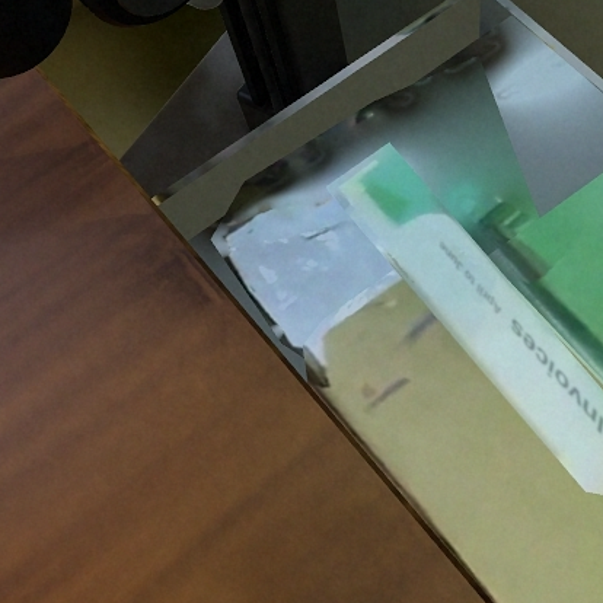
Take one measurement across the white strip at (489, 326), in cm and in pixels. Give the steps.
Real span ≈ 5.2 cm
Edges: (463, 350), (523, 298)
Apparent span = √((523 - 463)² + (350 - 298)²) = 79 px
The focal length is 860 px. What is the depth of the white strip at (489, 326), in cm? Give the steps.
Depth = focal length · real span / apparent span = 860 · 5.2 / 79 = 56.6 cm
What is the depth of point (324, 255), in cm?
60.9
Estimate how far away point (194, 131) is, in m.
1.301
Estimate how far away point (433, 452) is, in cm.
54.1
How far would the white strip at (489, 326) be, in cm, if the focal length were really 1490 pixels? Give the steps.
Depth = focal length · real span / apparent span = 1490 · 5.2 / 79 = 98.1 cm
